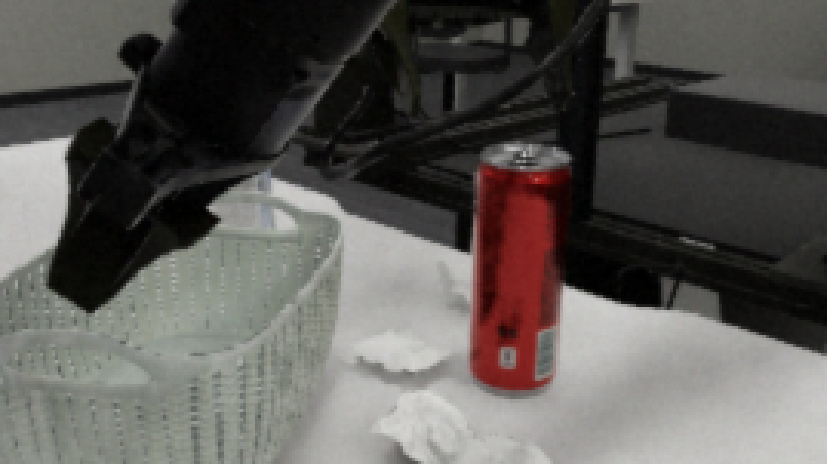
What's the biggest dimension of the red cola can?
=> 15.4 cm
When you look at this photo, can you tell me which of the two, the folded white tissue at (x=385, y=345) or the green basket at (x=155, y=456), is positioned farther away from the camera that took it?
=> the folded white tissue
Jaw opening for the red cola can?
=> 5.4 cm
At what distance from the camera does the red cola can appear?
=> 52.2 cm
